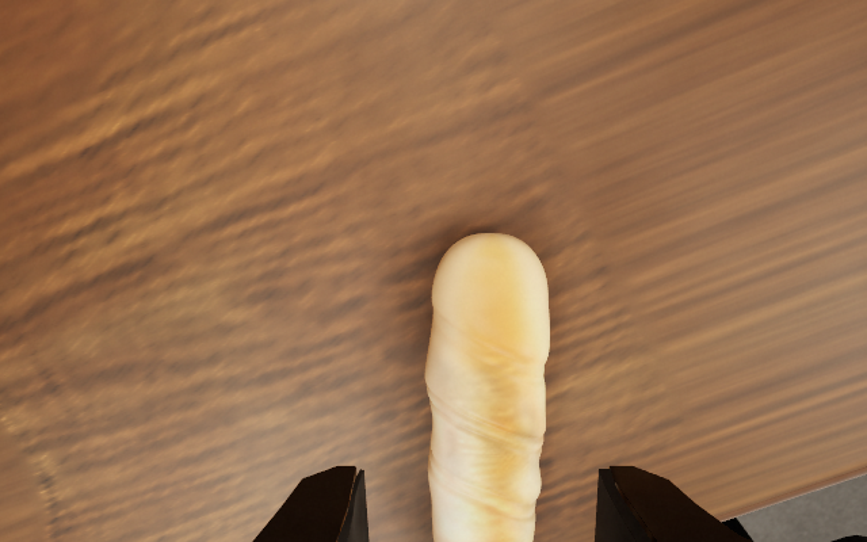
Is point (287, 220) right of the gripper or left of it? left
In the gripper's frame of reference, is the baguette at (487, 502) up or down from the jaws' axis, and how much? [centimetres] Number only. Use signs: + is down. 1.6
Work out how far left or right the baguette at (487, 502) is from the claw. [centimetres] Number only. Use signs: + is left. -0.4
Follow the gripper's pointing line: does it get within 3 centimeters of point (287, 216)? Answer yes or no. No
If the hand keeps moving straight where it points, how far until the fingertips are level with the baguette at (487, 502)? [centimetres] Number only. 2.6
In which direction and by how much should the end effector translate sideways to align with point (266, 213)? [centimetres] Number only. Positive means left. 5.6
